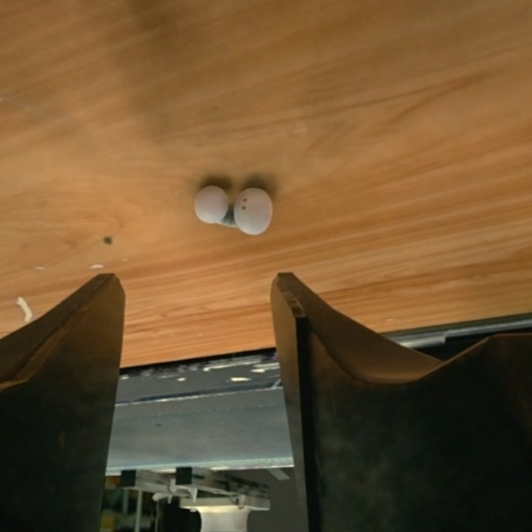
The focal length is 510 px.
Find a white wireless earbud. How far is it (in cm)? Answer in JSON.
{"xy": [208, 210], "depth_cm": 17.5}
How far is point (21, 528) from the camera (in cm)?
8.1
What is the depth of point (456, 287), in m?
0.253
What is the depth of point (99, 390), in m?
0.121
